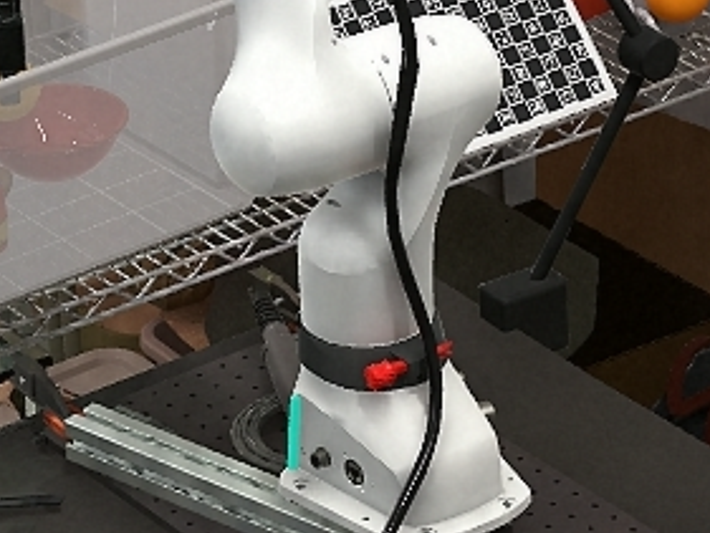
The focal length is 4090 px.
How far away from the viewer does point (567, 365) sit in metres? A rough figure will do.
About 3.7 m.

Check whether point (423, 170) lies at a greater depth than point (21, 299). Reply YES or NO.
NO.

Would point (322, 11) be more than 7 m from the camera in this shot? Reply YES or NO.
NO.

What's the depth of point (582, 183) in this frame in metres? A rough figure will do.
About 3.7 m.

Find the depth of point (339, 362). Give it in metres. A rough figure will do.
About 3.4 m.

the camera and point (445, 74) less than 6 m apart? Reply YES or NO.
YES.

